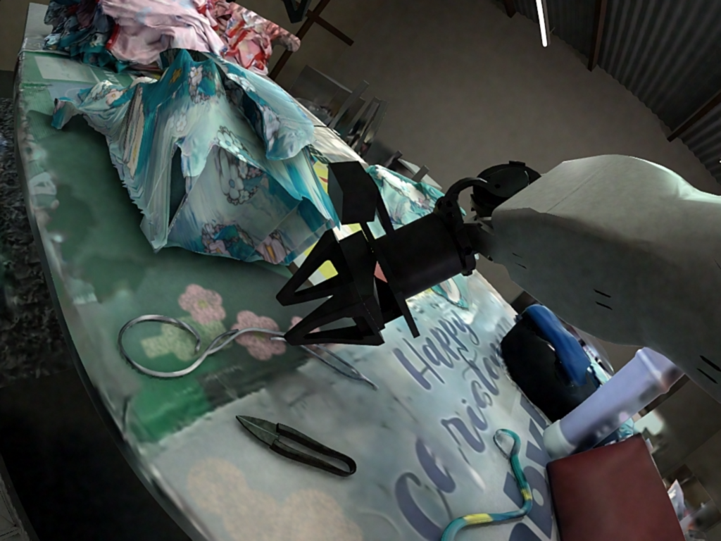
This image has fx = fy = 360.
- How far from the camera would you say the light blue floral garment at (280, 122) is?
- 301mm.
- Give the depth of point (276, 32) relative to the camera.
- 1060mm.
- Which is the closer of the two, point (506, 357) or point (222, 149)?
- Point (222, 149).
- Does point (211, 20) or point (555, 482) sit farther from the camera?
- Point (211, 20).
- Please report the distance between the lens and point (262, 20).
- 1012mm.
- what depth is point (51, 462) at
- 562mm.
